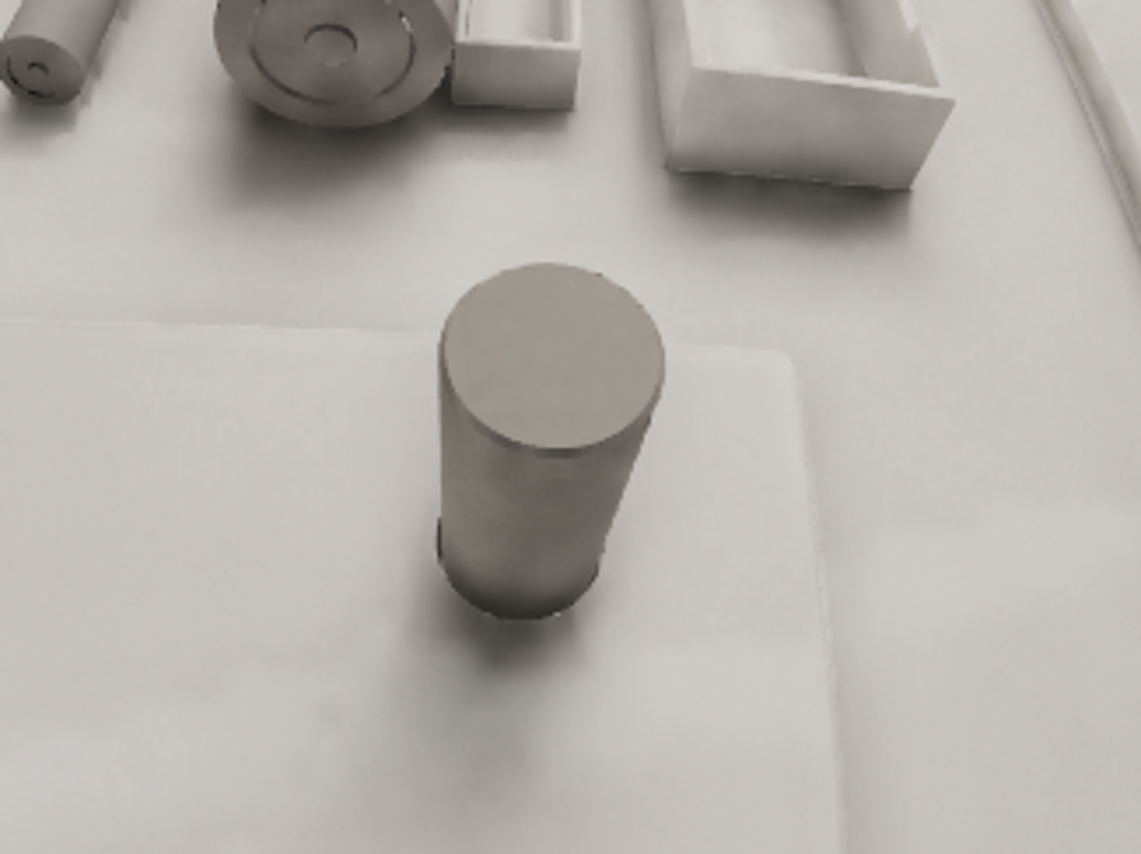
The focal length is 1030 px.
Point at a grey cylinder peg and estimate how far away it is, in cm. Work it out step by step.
Position in the image: (551, 393)
Edges: (441, 441), (643, 441)
Span in the image = 643 − 441 = 202 px
Physical span ≈ 1.5 cm
Depth = focal length × physical span / span in the image = 1030 × 1.5 / 202 = 7.6 cm
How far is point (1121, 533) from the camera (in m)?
0.124
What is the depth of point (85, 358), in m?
0.108
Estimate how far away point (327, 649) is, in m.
0.095
